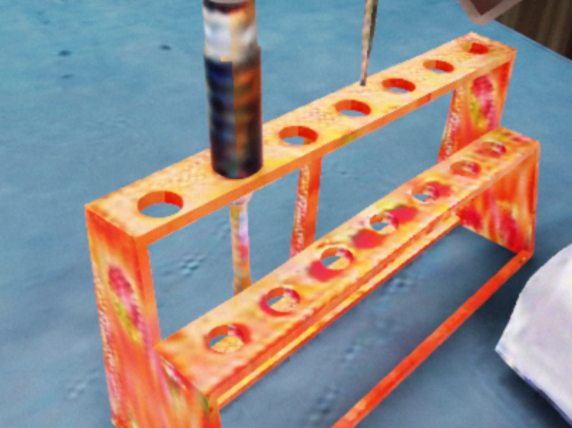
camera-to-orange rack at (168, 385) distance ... 7.6 in
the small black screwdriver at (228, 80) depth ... 6.9 in
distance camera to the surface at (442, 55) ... 10.5 in
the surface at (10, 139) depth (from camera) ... 14.6 in
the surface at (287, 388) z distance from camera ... 9.8 in
